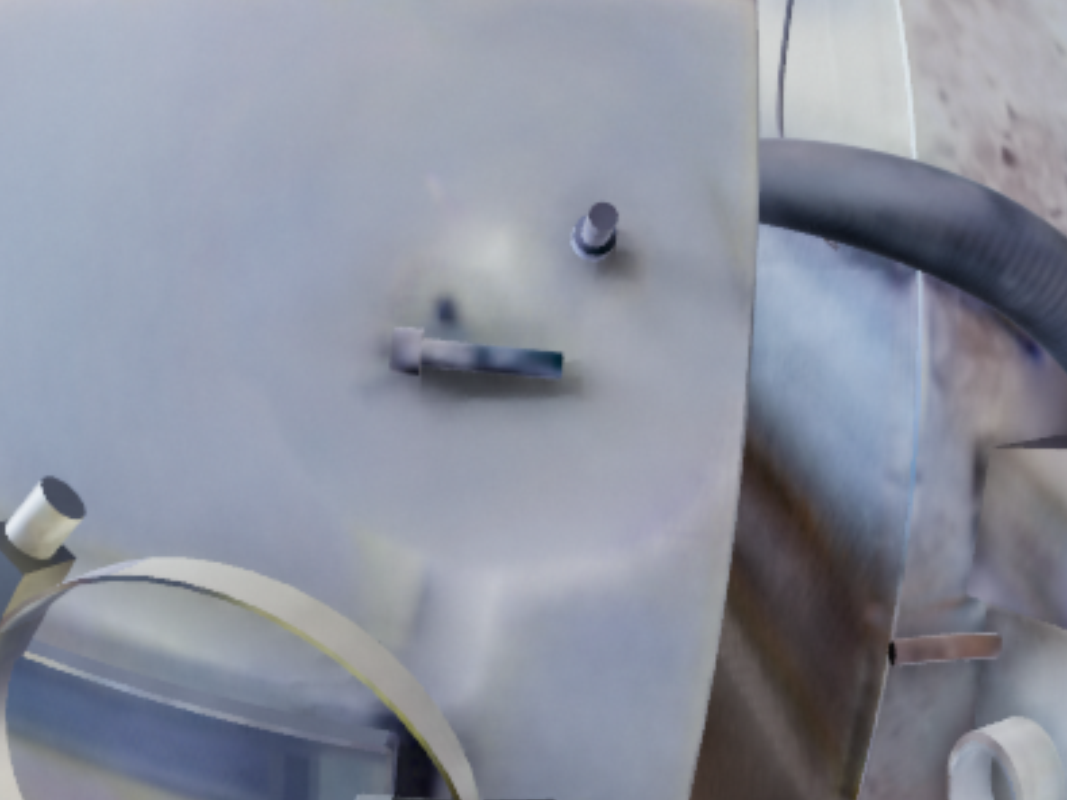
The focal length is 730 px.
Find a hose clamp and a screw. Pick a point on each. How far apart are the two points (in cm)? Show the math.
Hose clamp: pixel (25, 574), depth ≈ 7.8 cm
Screw: pixel (530, 360), depth ≈ 12.7 cm
Difference in the image plane ≈ 7.3 cm
Depth difference = 12.7 - 7.8 = 4.9 cm
Distance = sqrt(difference in the image plane^2 + depth difference^2) = sqrt(7.3^2 + 4.9^2) = 8.8 cm
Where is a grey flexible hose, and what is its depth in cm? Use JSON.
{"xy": [927, 225], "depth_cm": 28.8}
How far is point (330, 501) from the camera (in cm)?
13.0
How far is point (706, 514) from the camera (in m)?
0.130
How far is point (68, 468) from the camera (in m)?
0.131
